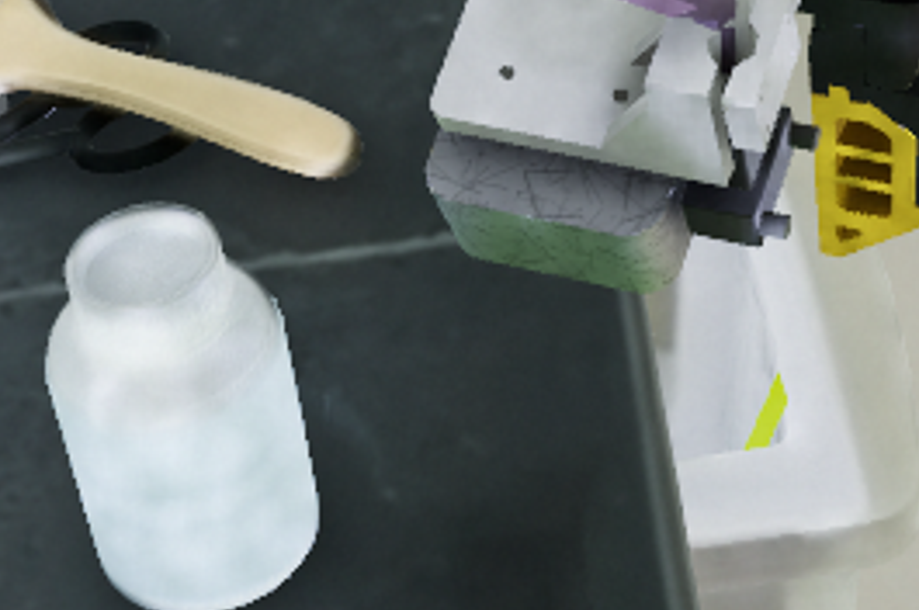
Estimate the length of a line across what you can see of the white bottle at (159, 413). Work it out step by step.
Real size ≈ 5.0 cm
Opposite edges: (65, 441), (293, 374)
Apparent size = √((293 − 65)² + (441 − 374)²) = 238 px
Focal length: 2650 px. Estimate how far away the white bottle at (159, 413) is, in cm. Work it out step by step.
Depth = focal length × real size / apparent size = 2650 × 5.0 / 238 = 55.7 cm
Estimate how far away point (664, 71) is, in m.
0.400
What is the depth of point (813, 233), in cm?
128.7
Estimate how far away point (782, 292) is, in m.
1.266
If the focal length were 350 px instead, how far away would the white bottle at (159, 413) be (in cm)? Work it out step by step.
Depth = focal length × real size / apparent size = 350 × 5.0 / 238 = 7.4 cm
